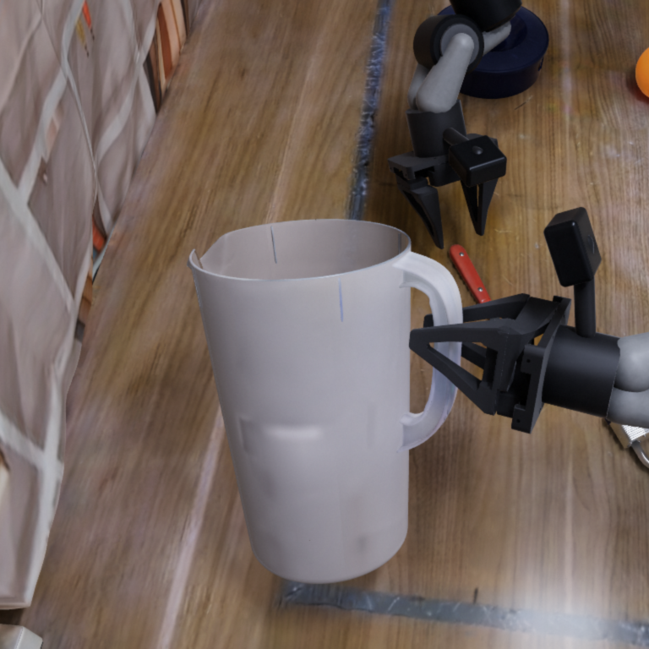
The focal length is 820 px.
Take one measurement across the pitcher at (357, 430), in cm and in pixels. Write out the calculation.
Real span ~ 28.7 cm
Edges: (309, 219), (387, 560)
Apparent span = sqrt((387 - 309)**2 + (560 - 219)**2) = 350 px
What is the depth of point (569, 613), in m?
0.725
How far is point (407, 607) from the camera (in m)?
0.722
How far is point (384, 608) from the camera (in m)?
0.721
